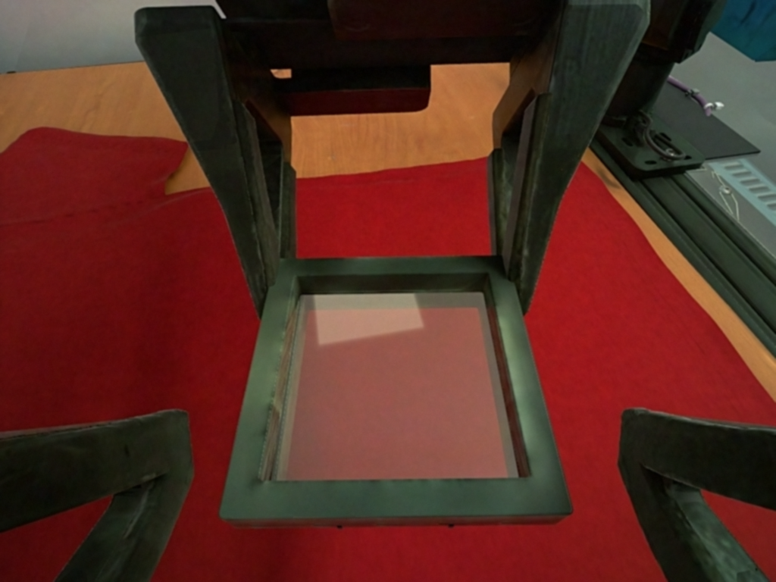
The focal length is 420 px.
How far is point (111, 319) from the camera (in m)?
0.29
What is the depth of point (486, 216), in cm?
34.8
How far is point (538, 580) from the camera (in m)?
0.19
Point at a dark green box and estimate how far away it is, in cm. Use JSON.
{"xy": [414, 342], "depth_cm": 11.4}
